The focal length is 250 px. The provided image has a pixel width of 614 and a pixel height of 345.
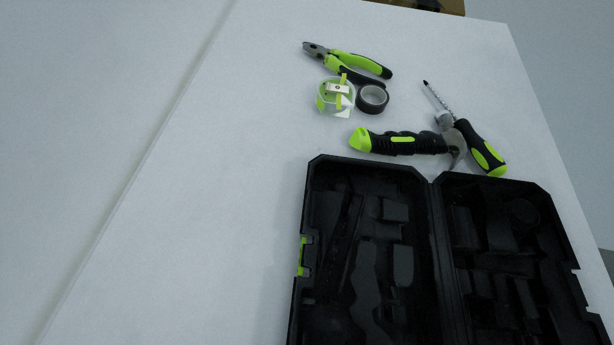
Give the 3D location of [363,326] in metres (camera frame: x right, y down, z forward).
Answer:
(0.053, 0.145, 0.231)

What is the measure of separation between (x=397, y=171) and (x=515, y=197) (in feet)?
0.569

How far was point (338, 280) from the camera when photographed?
0.262m

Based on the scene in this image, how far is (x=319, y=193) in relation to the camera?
0.291m

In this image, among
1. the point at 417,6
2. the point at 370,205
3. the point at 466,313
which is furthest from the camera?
the point at 417,6

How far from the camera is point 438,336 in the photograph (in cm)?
23.2

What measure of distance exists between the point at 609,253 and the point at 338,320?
1148mm

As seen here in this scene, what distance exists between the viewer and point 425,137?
1.146 feet

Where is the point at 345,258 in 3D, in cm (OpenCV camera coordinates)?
(4.2, 9.5, 27.2)

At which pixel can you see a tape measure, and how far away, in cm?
[341, 100], 36.5 cm

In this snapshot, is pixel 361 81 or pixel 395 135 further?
pixel 361 81

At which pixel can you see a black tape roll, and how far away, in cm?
(366,108), 38.3 cm

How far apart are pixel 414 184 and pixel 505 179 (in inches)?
4.58

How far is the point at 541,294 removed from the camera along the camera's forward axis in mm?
262

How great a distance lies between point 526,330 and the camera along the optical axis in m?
0.240

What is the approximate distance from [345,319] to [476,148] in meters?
0.292

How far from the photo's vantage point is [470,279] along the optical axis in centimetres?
26.1

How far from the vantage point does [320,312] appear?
250 millimetres

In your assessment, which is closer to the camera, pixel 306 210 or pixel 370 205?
pixel 306 210
